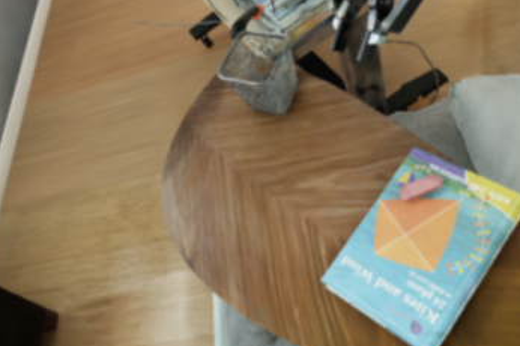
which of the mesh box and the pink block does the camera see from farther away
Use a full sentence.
Comparing the pink block and the mesh box, the more distant object is the mesh box.
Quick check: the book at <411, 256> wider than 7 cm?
yes
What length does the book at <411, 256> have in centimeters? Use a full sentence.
The overall length of the book at <411, 256> works out to 23.6 cm.
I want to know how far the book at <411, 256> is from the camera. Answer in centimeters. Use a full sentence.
The distance from the camera to the book at <411, 256> is 63.8 cm.
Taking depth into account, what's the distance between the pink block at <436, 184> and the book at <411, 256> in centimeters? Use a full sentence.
Taking depth into account, the pink block at <436, 184> and the book at <411, 256> are 10.3 cm apart.
